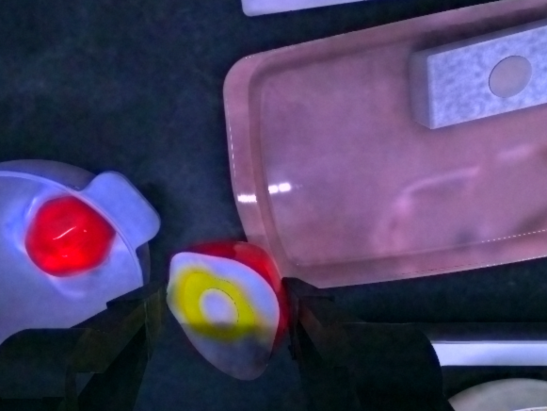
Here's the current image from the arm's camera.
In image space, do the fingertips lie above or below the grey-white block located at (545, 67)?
below
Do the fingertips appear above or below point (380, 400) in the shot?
above
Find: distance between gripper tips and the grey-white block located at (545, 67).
18cm
